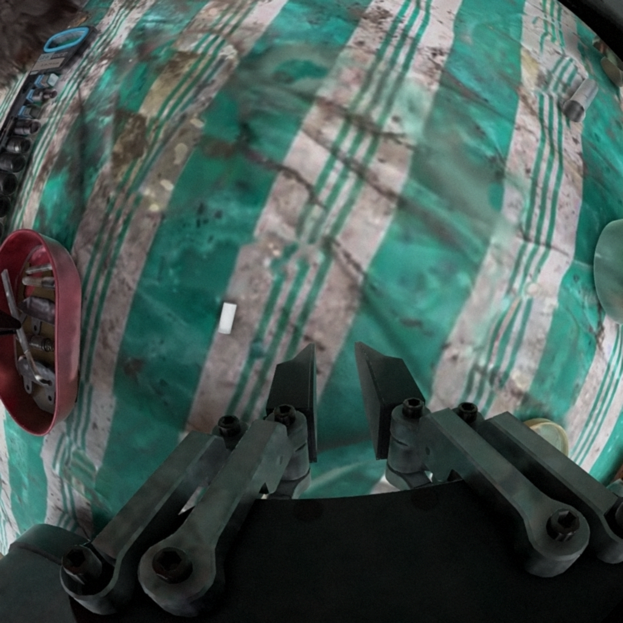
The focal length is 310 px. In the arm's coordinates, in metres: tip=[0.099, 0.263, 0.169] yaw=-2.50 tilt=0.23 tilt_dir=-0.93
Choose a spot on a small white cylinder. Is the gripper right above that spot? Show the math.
Small white cylinder: pixel (228, 312)
Going straight down, the gripper lands at: (328, 325)
Error right in the picture ≈ -0.071 m
Error up in the picture ≈ 0.013 m
Picture right, in the arm's axes = (cos(yaw), sin(yaw)) = (cos(-2.50), sin(-2.50)) = (-0.801, -0.598)
Picture up, in the arm's axes = (-sin(yaw), cos(yaw)) = (0.598, -0.801)
Move = error right × picture right + error up × picture up = -0.071 × (-0.801, -0.598) + 0.013 × (0.598, -0.801) = (0.065, 0.032) m
New position = tip + move = (0.099, 0.263) + (0.065, 0.032) = (0.164, 0.295) m
Length of the move = √(0.065² + 0.032²) = 0.072 m
Lined up (within 0.02 m)? 0.072 ≥ 0.02, so no
